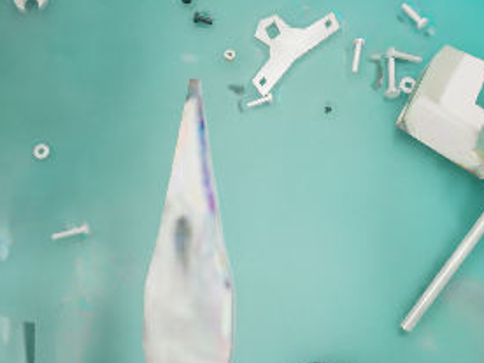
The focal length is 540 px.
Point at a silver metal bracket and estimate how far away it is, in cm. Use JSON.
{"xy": [284, 53], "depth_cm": 28.0}
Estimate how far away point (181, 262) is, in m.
0.112
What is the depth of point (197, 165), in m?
0.118
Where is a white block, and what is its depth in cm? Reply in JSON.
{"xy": [483, 144], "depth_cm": 23.5}
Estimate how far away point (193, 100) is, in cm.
12.3
